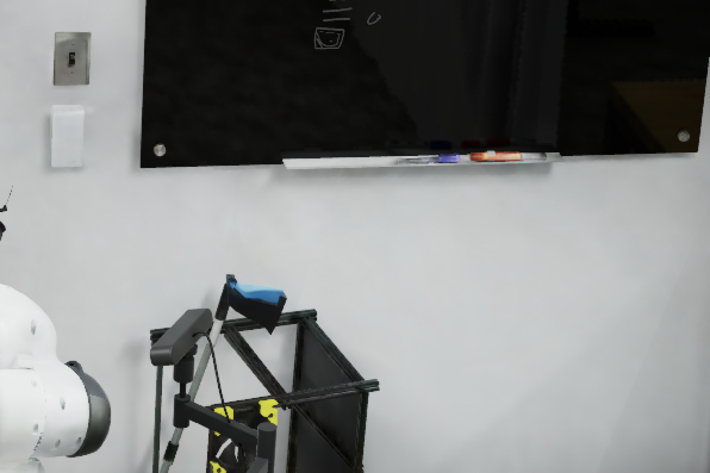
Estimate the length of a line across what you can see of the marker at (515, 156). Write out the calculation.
Actual size: about 16.3 cm
Opposite edges: (469, 156), (546, 156)
Size in pixels = 546 - 469 = 77 px
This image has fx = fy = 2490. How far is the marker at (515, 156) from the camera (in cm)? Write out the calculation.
Depth = focal length * actual size / size in pixels = 2490 * 16.3 / 77 = 527.1 cm
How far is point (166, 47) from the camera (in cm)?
491.4
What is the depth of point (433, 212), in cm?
520.8
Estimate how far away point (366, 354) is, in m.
5.32
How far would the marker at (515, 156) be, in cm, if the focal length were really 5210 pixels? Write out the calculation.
Depth = focal length * actual size / size in pixels = 5210 * 16.3 / 77 = 1102.9 cm
